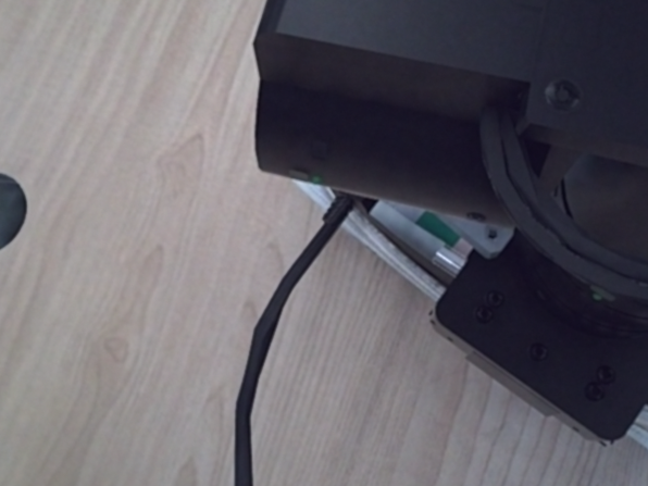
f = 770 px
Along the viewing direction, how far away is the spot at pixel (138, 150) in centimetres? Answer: ~42.4cm.
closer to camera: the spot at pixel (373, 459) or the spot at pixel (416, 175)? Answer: The spot at pixel (416, 175).
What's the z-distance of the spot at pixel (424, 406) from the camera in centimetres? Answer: ~37.5cm.
